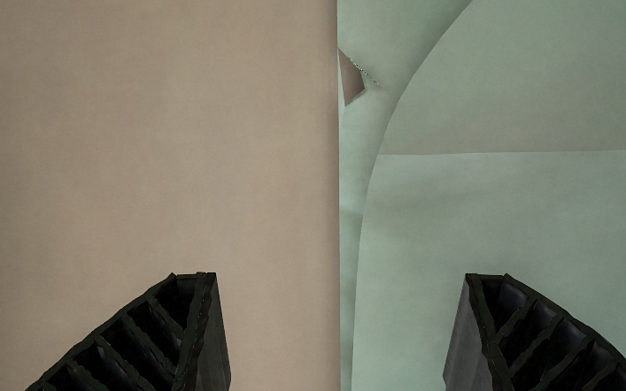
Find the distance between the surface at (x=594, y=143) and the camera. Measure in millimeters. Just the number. 121
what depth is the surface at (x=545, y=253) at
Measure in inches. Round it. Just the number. 5
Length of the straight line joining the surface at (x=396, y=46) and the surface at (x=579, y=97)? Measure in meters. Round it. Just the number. 0.04
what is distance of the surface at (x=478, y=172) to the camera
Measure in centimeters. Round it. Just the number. 12
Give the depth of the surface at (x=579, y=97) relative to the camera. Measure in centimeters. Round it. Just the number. 12
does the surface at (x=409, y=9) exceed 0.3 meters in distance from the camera No.
